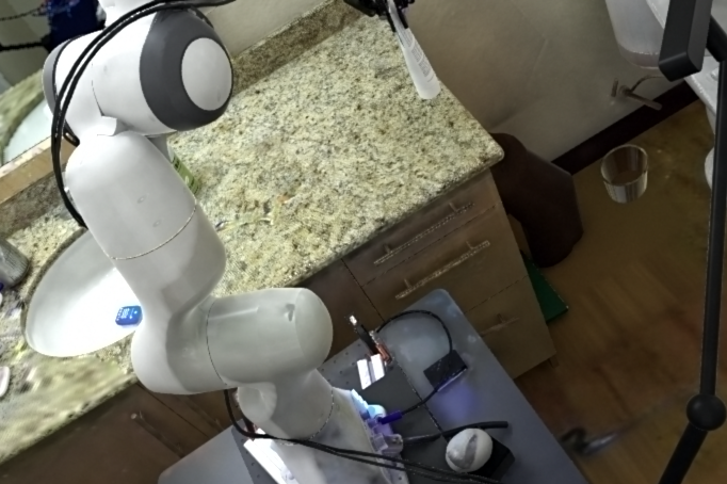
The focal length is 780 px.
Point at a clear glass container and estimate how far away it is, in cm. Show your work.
Location: (620, 182)
Edges: (615, 148), (639, 197)
Apparent size = √((639 - 615)² + (197 - 148)²) = 55 px
Physical size ≈ 15.5 cm
Depth = focal length × physical size / apparent size = 780 × 15.5 / 55 = 219.8 cm
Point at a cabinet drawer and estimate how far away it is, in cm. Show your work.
Location: (487, 263)
Edges: (382, 318), (514, 238)
Apparent size = √((514 - 382)² + (318 - 238)²) = 154 px
Physical size ≈ 31.0 cm
Depth = focal length × physical size / apparent size = 780 × 31.0 / 154 = 157.0 cm
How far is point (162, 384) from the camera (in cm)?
92.6
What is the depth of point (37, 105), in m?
1.557
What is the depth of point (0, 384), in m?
1.447
